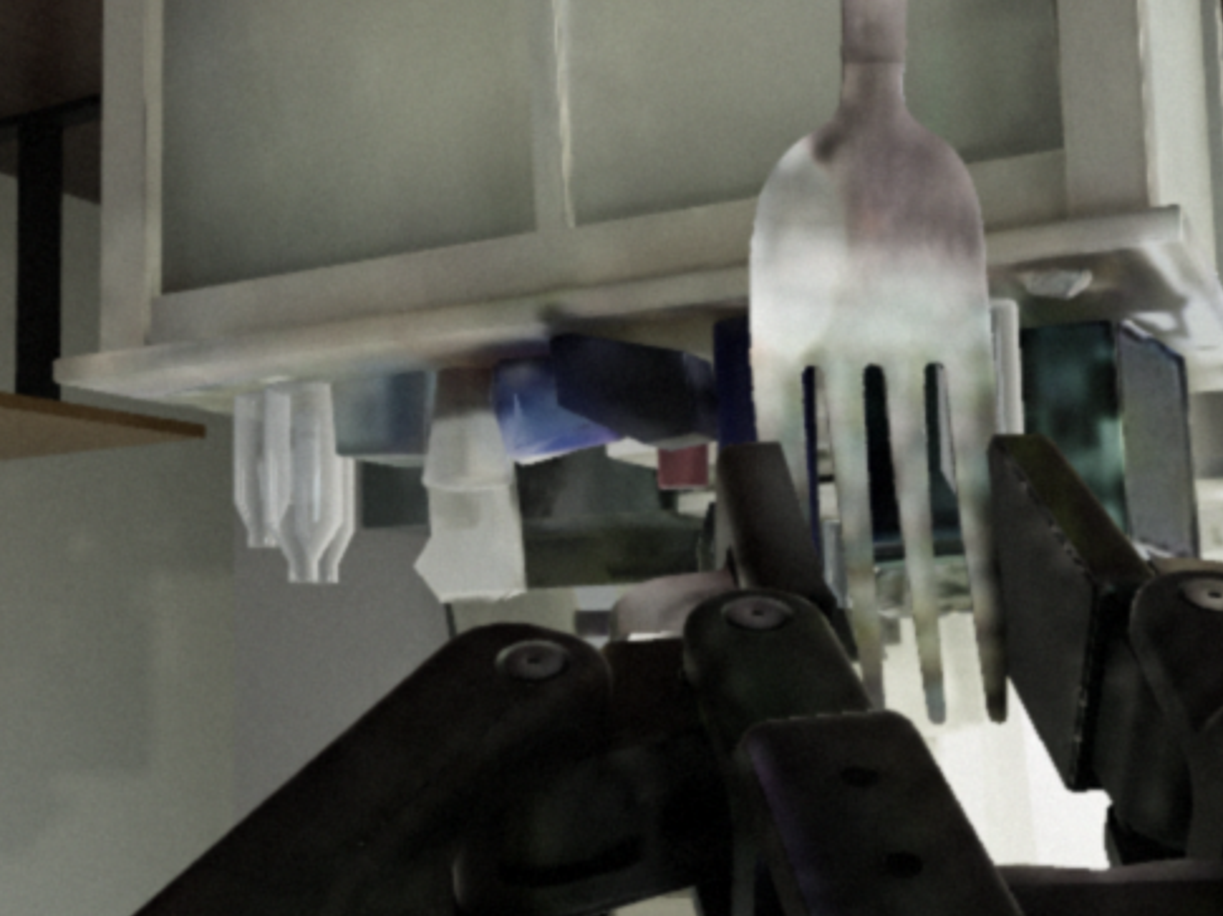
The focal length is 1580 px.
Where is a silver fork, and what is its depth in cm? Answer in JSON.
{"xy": [823, 225], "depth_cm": 17.4}
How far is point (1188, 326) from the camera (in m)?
1.345
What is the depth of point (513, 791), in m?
0.114
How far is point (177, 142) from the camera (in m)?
1.516
